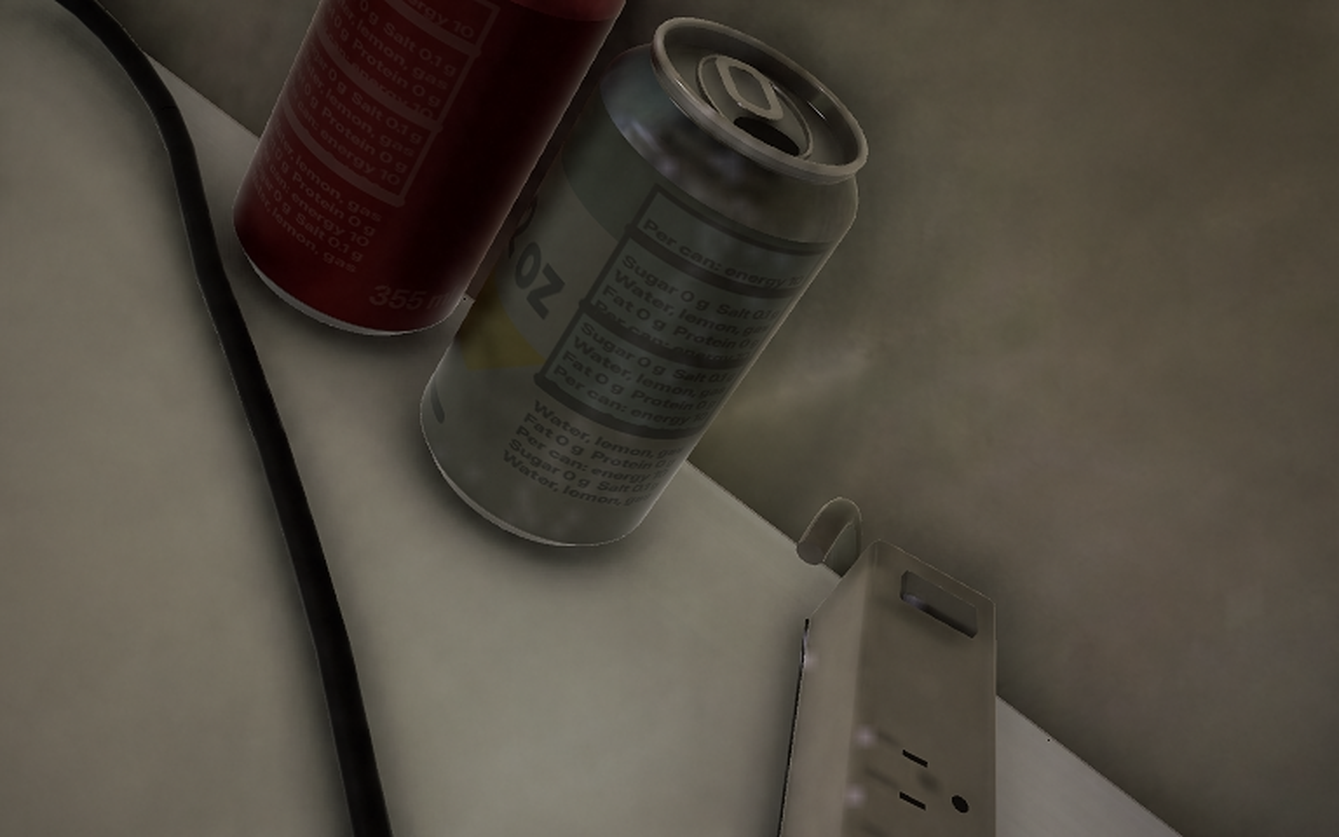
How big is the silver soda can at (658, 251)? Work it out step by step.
Real size ~ 13.1 cm
Opposite edges: (482, 515), (788, 57)
Size in the image = sqrt((788 - 482)**2 + (515 - 57)**2) = 551 px
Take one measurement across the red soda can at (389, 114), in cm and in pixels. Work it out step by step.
Real size ~ 6.3 cm
Opposite edges: (294, 62), (521, 188)
Size in the image = sqrt((521 - 294)**2 + (188 - 62)**2) = 260 px
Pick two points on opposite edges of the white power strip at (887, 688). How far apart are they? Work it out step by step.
Real size ~ 4.9 cm
Opposite edges: (797, 688), (995, 688)
Size in the image = 995 - 797 = 198 px
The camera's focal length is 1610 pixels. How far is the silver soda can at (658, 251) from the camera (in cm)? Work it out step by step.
Distance = focal length * real size / size in the image = 1610 * 13.1 / 551 = 38.3 cm
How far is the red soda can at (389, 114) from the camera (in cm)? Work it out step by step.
Distance = focal length * real size / size in the image = 1610 * 6.3 / 260 = 39.0 cm
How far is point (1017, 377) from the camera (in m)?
0.424
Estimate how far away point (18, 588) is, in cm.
31.6
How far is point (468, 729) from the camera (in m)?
0.347
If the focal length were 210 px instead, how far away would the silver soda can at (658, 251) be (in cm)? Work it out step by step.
Distance = focal length * real size / size in the image = 210 * 13.1 / 551 = 5.0 cm
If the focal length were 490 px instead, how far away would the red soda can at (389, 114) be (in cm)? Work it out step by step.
Distance = focal length * real size / size in the image = 490 * 6.3 / 260 = 11.9 cm
